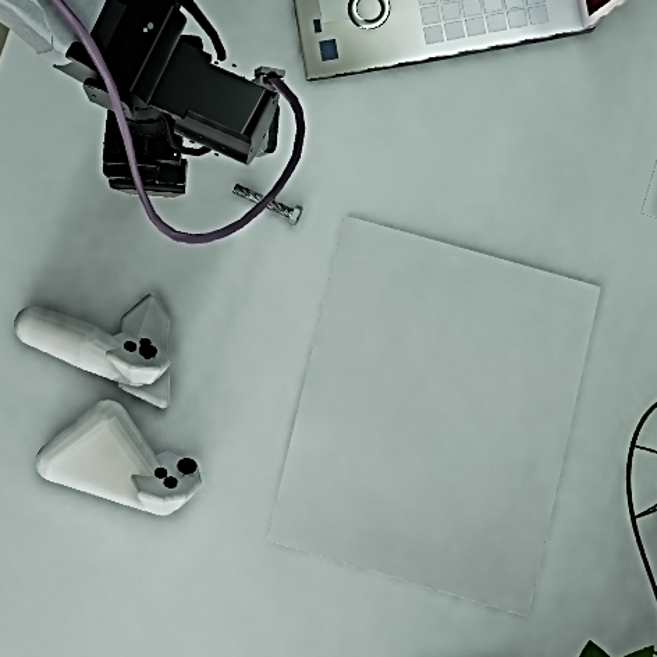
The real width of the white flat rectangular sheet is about 0.23 m.
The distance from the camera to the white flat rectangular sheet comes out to 1.55 m.
